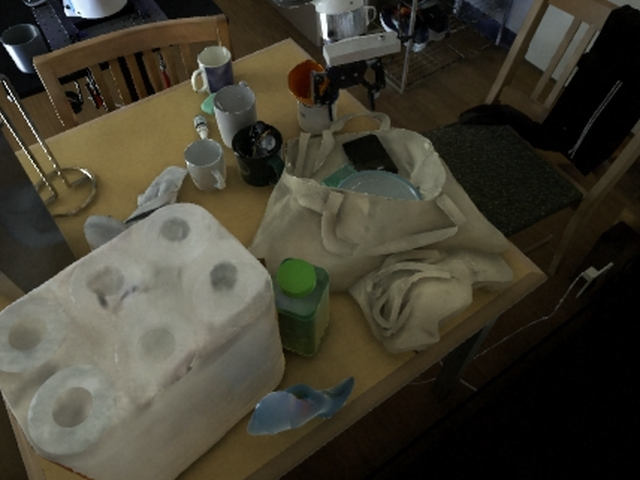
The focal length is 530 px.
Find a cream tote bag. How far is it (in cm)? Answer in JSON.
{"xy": [299, 214], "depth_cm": 94.4}
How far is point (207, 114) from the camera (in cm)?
124.5
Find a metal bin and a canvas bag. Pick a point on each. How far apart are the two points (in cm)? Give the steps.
Metal bin: at (20, 240), depth ≈ 84.2 cm
Canvas bag: at (413, 278), depth ≈ 84.0 cm
Gap in the image plane ≈ 63.0 cm
Depth gap = 84.2 - 84.0 = 0.2 cm
Distance = √(gap in the image plane² + depth gap²) = √(63.0² + 0.2²) = 63.0 cm
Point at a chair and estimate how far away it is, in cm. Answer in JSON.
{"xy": [84, 50], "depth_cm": 125.3}
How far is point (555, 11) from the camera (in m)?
2.27
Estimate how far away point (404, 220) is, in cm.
89.1
